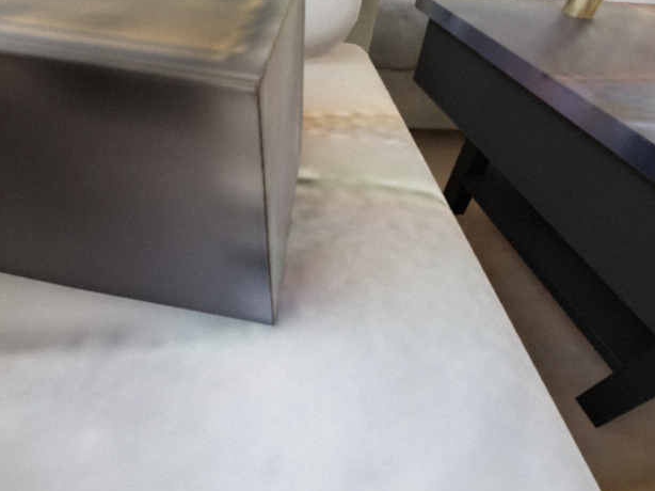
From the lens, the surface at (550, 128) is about 40.8cm away.
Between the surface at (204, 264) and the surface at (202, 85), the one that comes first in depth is the surface at (202, 85).
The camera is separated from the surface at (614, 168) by 34.8cm.
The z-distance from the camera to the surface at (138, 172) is 13.2cm.
